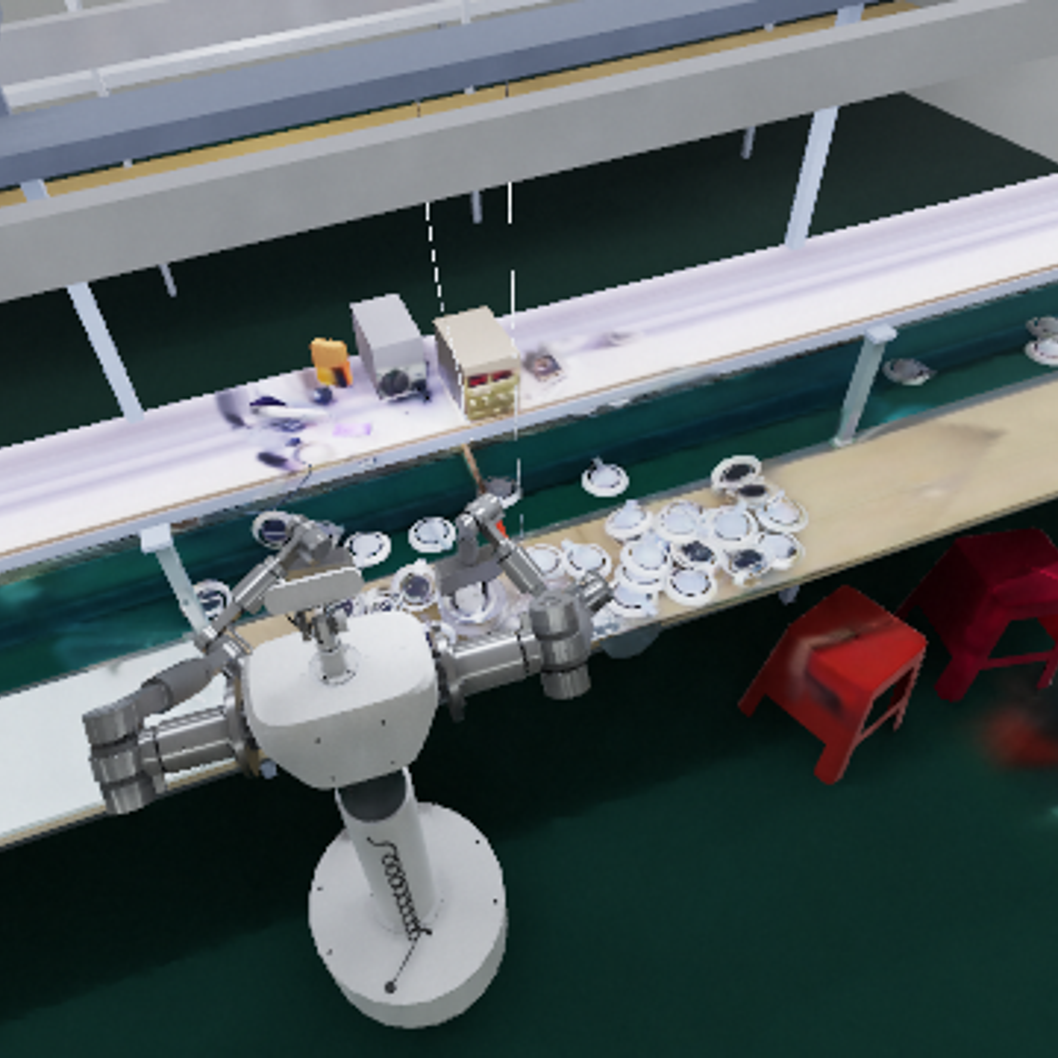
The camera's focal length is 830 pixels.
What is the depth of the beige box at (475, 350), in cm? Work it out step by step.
True size ≈ 26.9 cm
Opposite edges: (466, 312), (492, 416)
Size in the image = √((492 − 466)² + (416 − 312)²) = 107 px
Depth = focal length × true size ÷ size in the image = 830 × 26.9 ÷ 107 = 208.7 cm
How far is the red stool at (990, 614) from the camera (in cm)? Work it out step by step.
True size ≈ 51.0 cm
Opposite edges: (937, 561), (1051, 675)
Size in the image = √((1051 − 937)² + (675 − 561)²) = 161 px
Depth = focal length × true size ÷ size in the image = 830 × 51.0 ÷ 161 = 262.9 cm
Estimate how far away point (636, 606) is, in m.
2.129
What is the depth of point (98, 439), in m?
2.097
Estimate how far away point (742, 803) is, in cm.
253.3
